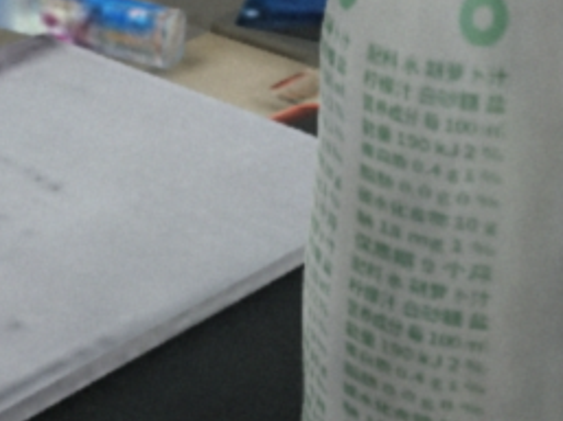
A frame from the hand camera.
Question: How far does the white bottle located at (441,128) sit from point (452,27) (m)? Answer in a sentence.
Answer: Measured point to point, point (452,27) and the white bottle located at (441,128) are 0.016 m apart.

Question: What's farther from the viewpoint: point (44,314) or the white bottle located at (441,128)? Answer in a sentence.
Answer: Out of point (44,314) and the white bottle located at (441,128), the one further from the camera is point (44,314).

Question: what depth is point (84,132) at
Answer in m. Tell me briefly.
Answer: Along the camera's viewing axis, point (84,132) is 0.482 m out.

